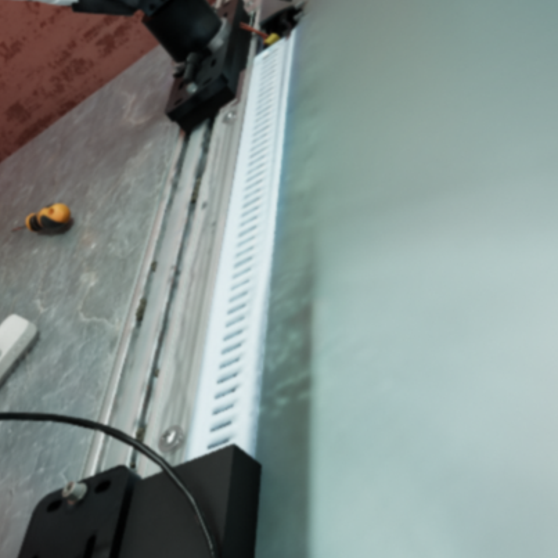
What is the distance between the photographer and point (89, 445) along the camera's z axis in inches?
17.14

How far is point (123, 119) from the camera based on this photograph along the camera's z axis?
0.866m

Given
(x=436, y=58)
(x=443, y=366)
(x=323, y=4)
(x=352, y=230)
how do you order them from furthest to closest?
(x=323, y=4) > (x=436, y=58) > (x=352, y=230) > (x=443, y=366)

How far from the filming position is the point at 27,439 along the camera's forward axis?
489mm

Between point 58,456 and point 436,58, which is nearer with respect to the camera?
point 58,456

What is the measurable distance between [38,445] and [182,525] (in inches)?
8.45

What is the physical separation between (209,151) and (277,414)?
13.56 inches

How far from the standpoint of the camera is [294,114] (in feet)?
1.842

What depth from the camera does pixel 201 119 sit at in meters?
0.689

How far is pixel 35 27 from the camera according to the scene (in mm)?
1060

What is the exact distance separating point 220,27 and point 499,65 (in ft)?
1.202

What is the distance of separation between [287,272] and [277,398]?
0.313 feet

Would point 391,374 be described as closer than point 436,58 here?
Yes

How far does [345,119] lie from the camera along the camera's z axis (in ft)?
1.647

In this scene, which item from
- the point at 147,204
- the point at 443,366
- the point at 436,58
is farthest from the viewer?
the point at 147,204

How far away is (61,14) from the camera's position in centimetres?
104.6

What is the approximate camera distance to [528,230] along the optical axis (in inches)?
12.59

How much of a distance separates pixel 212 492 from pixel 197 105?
460 mm

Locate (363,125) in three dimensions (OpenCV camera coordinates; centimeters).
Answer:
(5.7, -10.2, 48.1)

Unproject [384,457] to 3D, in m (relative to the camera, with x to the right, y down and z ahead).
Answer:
(0.043, 0.074, 0.283)

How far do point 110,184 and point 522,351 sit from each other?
0.551 meters

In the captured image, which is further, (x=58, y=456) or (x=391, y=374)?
(x=58, y=456)

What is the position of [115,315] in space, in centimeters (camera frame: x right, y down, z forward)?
(-12.3, 2.8, 53.2)
